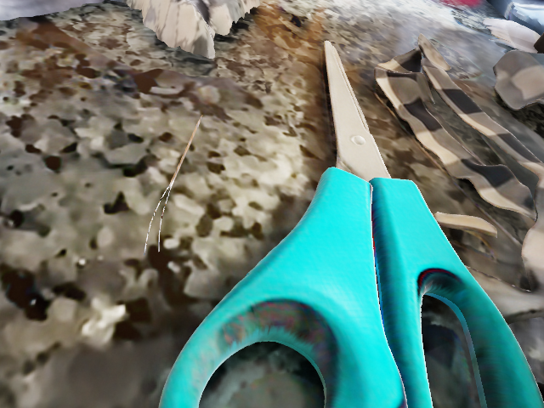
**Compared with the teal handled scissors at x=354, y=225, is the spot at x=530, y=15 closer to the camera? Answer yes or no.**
no

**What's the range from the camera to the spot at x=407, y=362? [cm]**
6.6 centimeters

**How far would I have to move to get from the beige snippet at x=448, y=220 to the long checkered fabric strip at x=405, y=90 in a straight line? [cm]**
7.2 centimeters

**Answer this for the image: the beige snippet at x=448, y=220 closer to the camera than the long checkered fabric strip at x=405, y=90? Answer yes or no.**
yes

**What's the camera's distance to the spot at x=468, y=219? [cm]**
10.9 centimeters

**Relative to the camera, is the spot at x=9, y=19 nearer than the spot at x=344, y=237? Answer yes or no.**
no

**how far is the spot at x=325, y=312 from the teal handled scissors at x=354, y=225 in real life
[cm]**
2.5 centimeters

